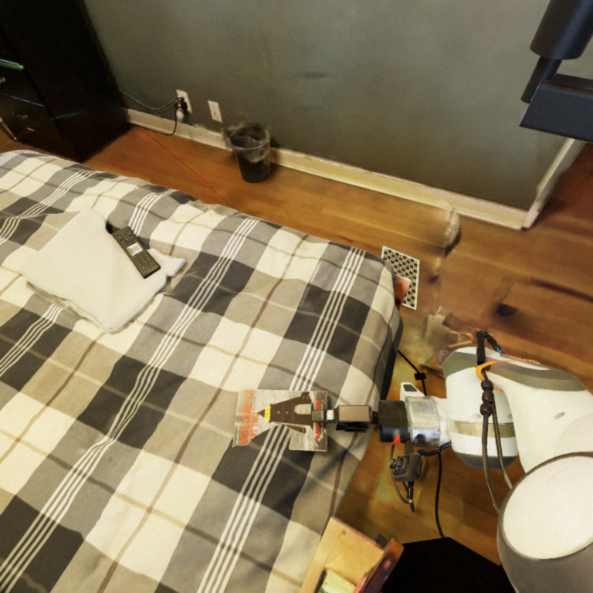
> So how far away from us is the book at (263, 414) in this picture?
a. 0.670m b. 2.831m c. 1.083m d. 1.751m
a
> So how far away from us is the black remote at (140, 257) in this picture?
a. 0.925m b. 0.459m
a
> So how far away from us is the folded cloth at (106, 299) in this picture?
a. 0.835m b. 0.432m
a
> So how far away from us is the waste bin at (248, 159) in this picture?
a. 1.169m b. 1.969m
b
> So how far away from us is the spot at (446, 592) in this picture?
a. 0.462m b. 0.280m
a
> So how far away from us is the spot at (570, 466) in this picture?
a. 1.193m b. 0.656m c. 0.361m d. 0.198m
d
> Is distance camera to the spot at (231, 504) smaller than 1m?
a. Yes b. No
a
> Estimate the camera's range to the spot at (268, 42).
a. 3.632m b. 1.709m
b
